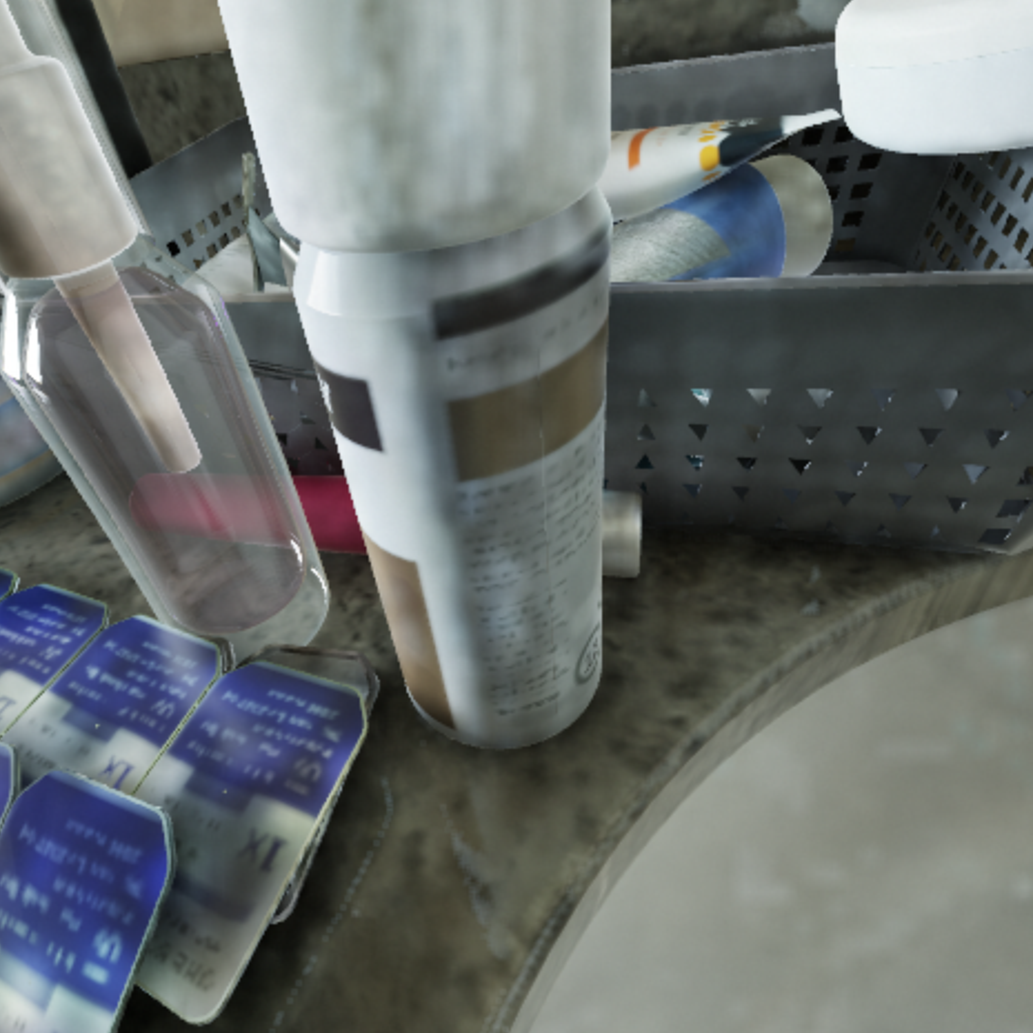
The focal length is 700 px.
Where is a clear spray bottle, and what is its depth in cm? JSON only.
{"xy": [201, 456], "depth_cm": 10.3}
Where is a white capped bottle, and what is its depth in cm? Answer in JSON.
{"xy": [503, 418], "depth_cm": 7.3}
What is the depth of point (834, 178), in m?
0.21
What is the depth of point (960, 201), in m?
0.18
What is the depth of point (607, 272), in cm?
7.4
